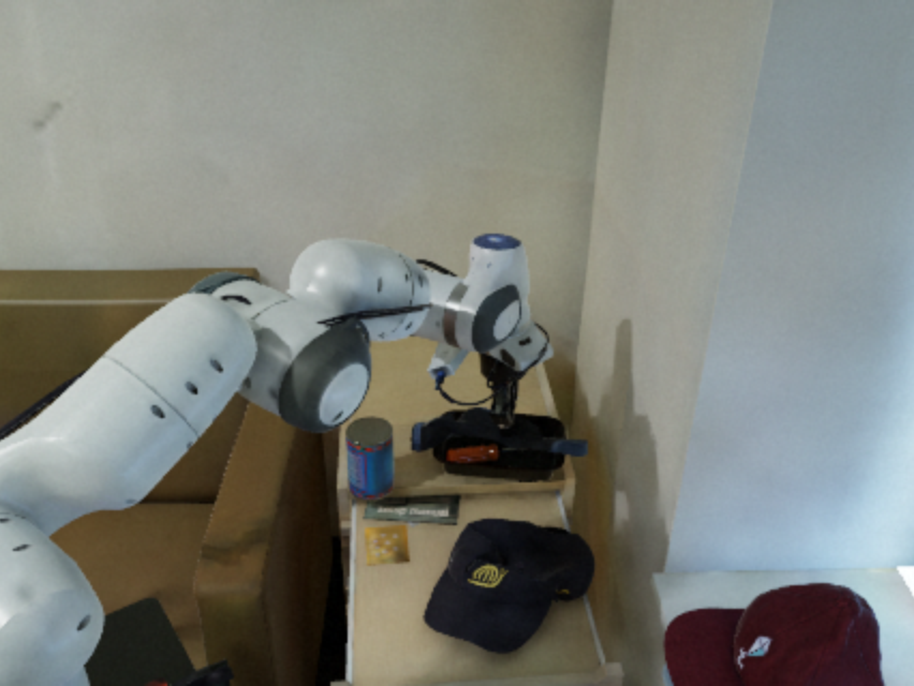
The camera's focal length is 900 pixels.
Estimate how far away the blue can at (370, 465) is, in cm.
144.2
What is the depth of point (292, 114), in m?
1.686
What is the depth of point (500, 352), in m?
1.314
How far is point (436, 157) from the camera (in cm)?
174.6
